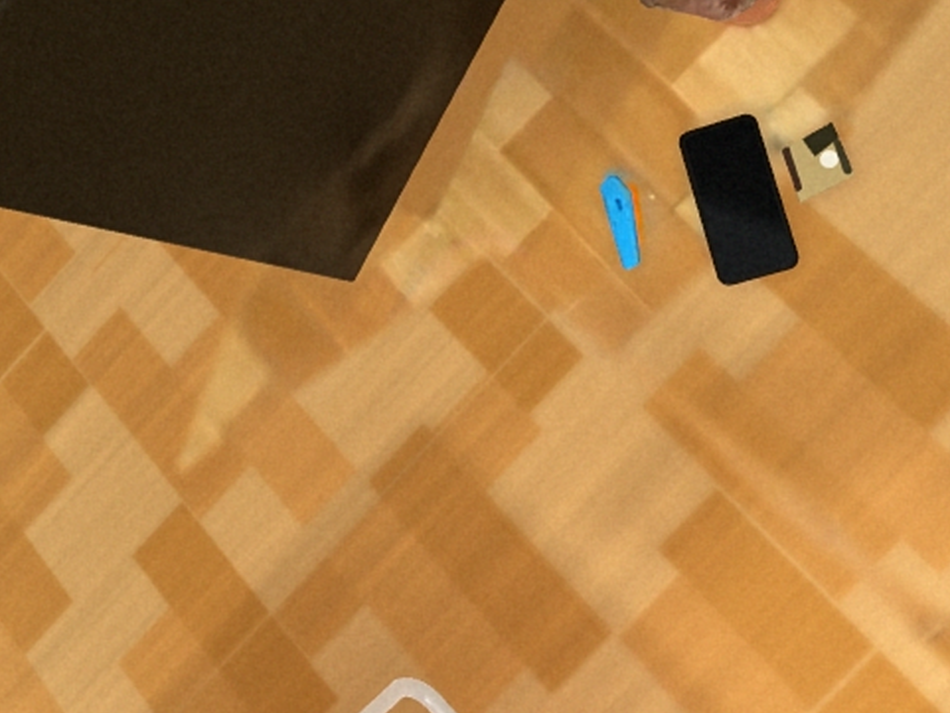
line length the black flat rectangle @ (739, 212) to the blue utility knife @ (617, 202) ... 11.6 cm
the black flat rectangle width, estimated ... 7.5 cm
the black flat rectangle estimated length ... 15.3 cm
